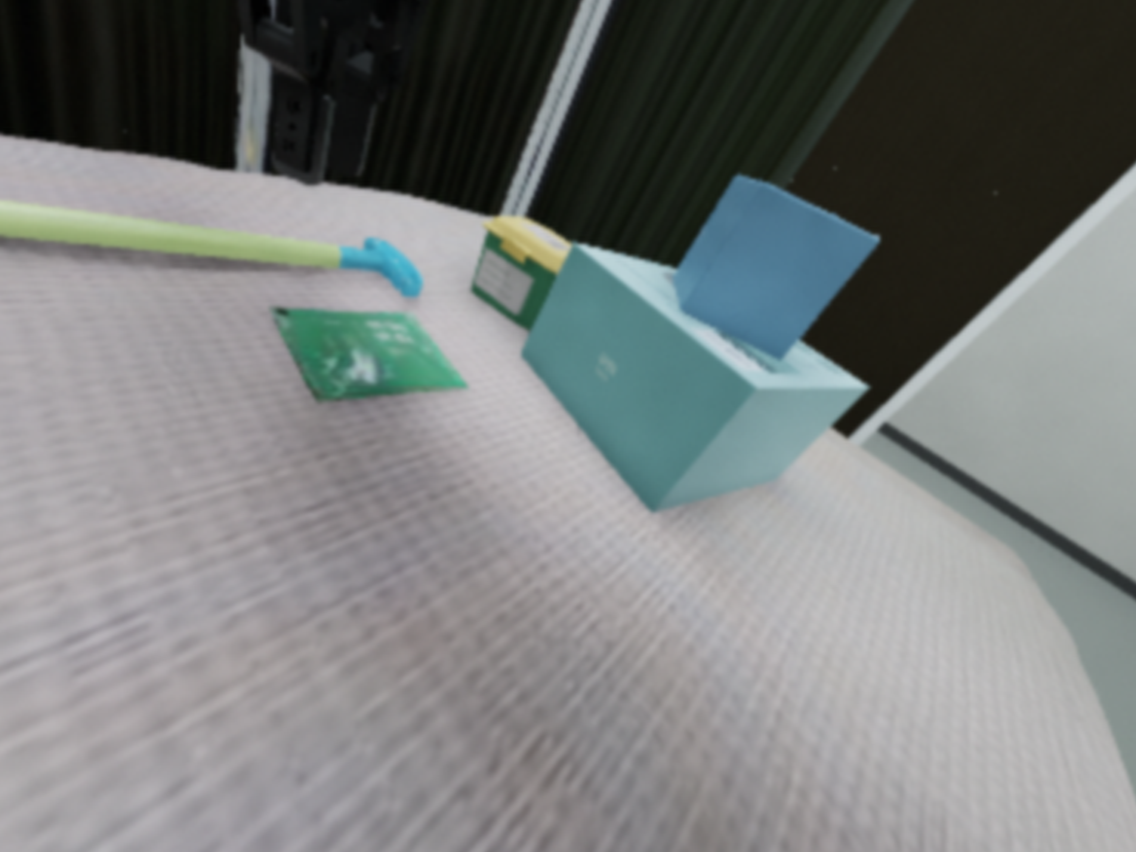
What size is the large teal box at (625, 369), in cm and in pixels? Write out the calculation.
Actual span ≈ 21.1 cm
Edge pixels: (537, 319), (790, 463)
Span in pixels = √((790 - 537)² + (463 - 319)²) = 291 px
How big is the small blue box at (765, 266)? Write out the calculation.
Actual span ≈ 9.2 cm
Edge pixels: (701, 234), (830, 299)
Span in pixels = √((830 - 701)² + (299 - 234)²) = 144 px
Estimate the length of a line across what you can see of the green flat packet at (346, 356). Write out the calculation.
Actual span ≈ 9.9 cm
Edge pixels: (290, 354), (450, 362)
Span in pixels = √((450 - 290)² + (362 - 354)²) = 160 px
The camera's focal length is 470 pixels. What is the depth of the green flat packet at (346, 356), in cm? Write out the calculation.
Depth = focal length × actual span / span in pixels = 470 × 9.9 / 160 = 29.1 cm
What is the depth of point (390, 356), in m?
0.288
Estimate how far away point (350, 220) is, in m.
0.464
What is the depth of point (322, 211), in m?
0.455
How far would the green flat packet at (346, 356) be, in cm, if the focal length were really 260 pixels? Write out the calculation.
Depth = focal length × actual span / span in pixels = 260 × 9.9 / 160 = 16.1 cm
